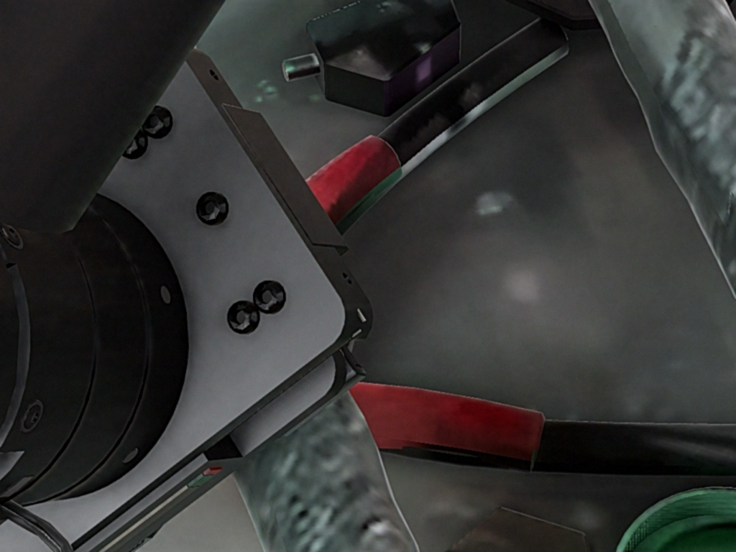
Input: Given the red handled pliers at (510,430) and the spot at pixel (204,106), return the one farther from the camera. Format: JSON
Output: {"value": "red handled pliers at (510,430)"}
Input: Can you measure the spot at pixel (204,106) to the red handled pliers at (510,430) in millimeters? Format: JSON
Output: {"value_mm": 172}
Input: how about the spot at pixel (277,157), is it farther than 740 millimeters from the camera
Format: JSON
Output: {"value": false}
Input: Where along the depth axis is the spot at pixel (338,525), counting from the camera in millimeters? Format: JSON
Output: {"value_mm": 434}
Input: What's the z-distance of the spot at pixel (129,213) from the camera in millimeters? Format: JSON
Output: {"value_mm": 389}
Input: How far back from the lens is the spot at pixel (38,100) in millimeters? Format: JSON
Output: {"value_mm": 288}
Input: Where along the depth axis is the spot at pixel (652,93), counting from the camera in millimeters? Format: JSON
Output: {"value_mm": 503}
